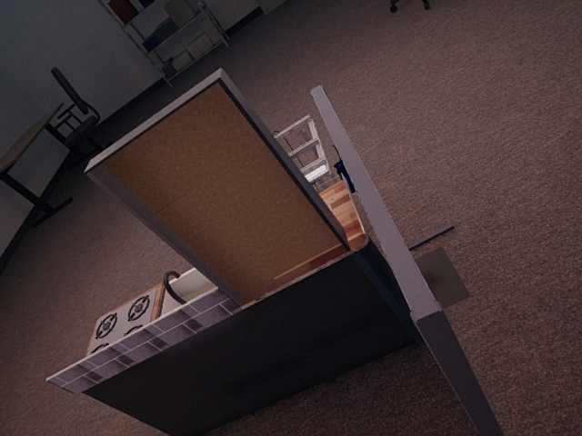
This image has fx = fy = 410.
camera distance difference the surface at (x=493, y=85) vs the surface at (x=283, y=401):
0.5 metres
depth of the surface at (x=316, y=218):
1.0 metres
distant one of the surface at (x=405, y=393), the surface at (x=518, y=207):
The surface at (x=518, y=207)
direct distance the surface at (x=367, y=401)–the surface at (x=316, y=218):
0.7 metres
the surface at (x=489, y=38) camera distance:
2.3 metres
